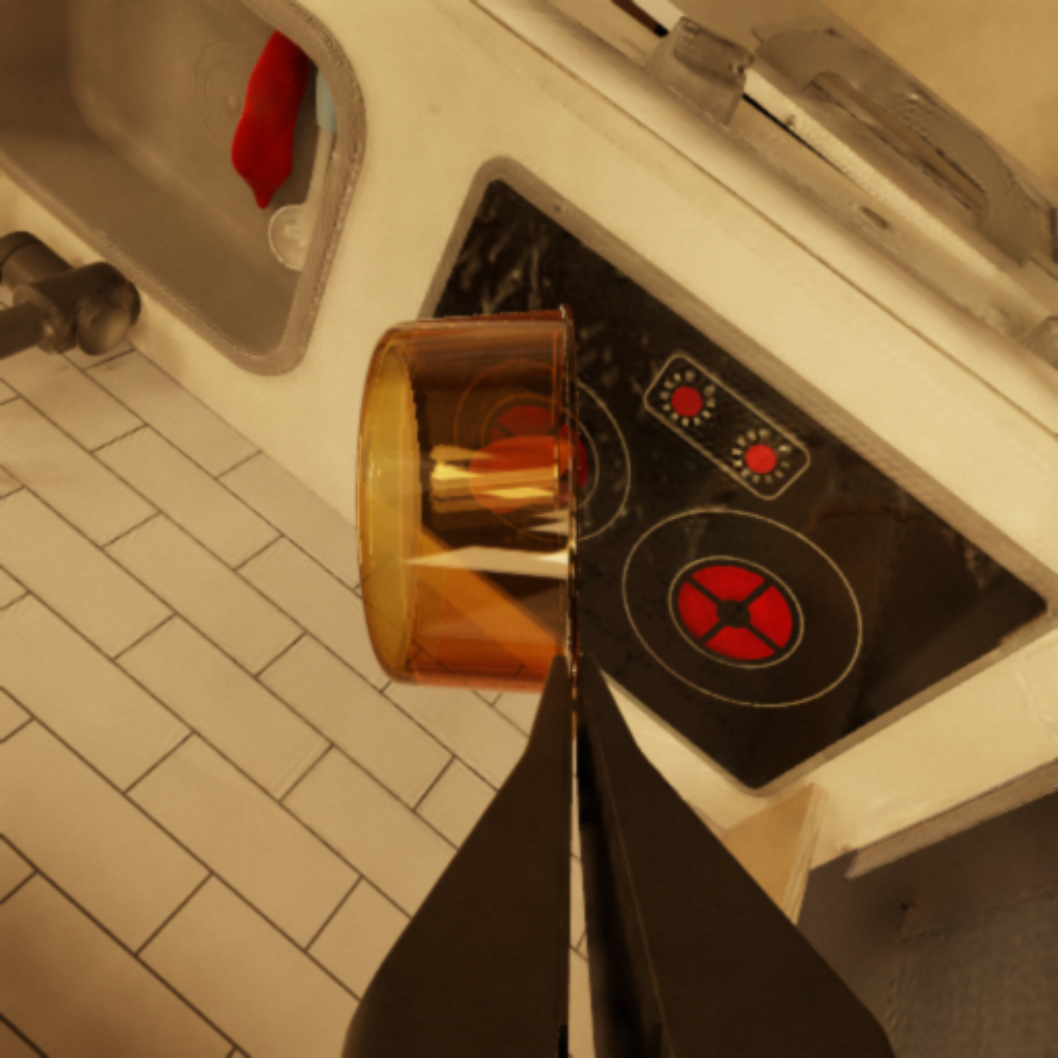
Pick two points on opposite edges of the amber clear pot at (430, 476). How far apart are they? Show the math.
True size ≈ 7.2 cm
Edges: (465, 316), (468, 689)
Apparent size = √((468 - 465)² + (689 - 316)²) = 373 px
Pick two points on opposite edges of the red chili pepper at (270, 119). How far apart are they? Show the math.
True size ≈ 2.6 cm
Edges: (242, 114), (295, 124)
Apparent size = √((295 - 242)² + (124 - 114)²) = 54 px
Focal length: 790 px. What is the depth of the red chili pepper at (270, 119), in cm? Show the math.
Distance = focal length × true size / apparent size = 790 × 2.6 / 54 = 38.0 cm
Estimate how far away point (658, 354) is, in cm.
31.1
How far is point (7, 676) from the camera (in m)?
0.333
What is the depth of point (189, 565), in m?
0.401
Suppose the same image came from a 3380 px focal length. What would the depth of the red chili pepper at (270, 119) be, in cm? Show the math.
Distance = focal length × true size / apparent size = 3380 × 2.6 / 54 = 162.7 cm
